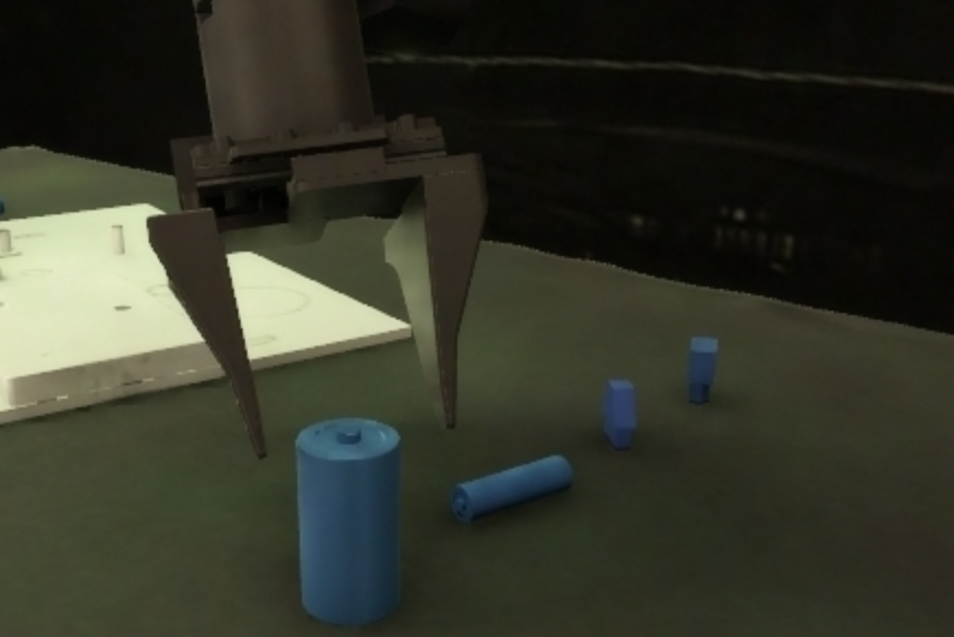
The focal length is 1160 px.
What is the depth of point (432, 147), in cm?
37.2
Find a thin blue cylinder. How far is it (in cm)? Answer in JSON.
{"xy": [495, 493], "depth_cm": 43.1}
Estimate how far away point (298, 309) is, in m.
0.664
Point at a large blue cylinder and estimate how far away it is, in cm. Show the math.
Pixel: (340, 484)
Endpoints: (347, 418), (347, 626)
Span in pixels = 626 - 418 = 208 px
True span: about 6.6 cm
Distance from the camera = focal length * true span / span in pixels = 1160 * 6.6 / 208 = 36.8 cm
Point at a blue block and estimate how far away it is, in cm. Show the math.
Pixel: (703, 381)
Endpoints: (698, 404), (704, 337)
Span in pixels = sqrt((704 - 698)^2 + (404 - 337)^2) = 67 px
True span: about 3.2 cm
Distance from the camera = focal length * true span / span in pixels = 1160 * 3.2 / 67 = 55.4 cm
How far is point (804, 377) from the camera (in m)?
0.577
